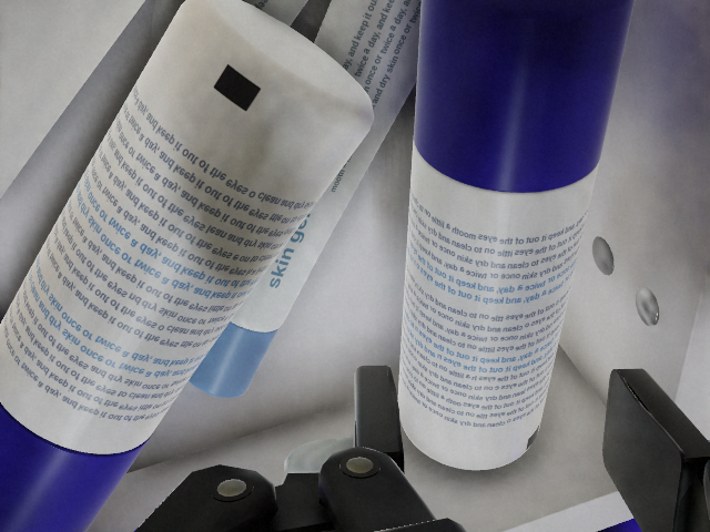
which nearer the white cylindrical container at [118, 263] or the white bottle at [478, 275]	The white cylindrical container.
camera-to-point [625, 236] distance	18.4 cm.
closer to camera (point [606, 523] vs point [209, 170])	Point [209, 170].
